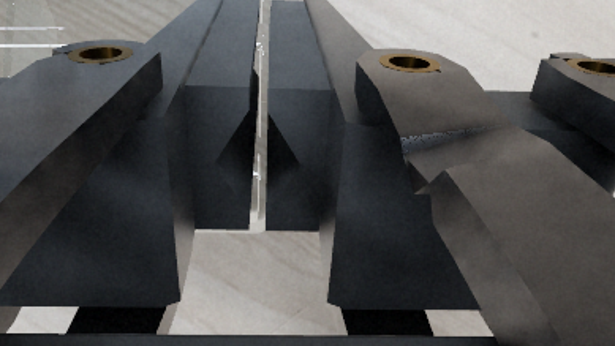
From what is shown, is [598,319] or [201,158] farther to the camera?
[201,158]

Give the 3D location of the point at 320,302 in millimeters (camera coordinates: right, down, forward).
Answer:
(3, 37, 137)

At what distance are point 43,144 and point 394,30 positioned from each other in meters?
0.128

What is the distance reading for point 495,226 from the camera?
0.079ft

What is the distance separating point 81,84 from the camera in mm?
37

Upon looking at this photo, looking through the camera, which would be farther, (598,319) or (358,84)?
(358,84)

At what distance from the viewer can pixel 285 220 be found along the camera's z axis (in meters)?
0.065

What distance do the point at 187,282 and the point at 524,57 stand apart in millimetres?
120

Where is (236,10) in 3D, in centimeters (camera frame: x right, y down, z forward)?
(-1.4, -3.2, 9.1)

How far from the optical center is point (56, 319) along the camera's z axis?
0.131 m

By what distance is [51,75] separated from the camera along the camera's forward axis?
0.127 feet

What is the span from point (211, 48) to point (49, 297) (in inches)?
1.53

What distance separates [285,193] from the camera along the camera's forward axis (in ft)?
0.207

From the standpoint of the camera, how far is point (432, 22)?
0.143 m

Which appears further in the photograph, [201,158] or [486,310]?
[201,158]

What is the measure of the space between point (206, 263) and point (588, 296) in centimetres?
12.3

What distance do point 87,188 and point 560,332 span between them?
0.137 ft

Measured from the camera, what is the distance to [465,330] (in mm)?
140

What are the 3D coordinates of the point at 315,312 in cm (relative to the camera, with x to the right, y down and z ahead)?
(0.2, 3.9, 13.7)

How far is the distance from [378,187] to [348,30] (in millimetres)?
39

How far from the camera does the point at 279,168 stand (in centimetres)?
6.9
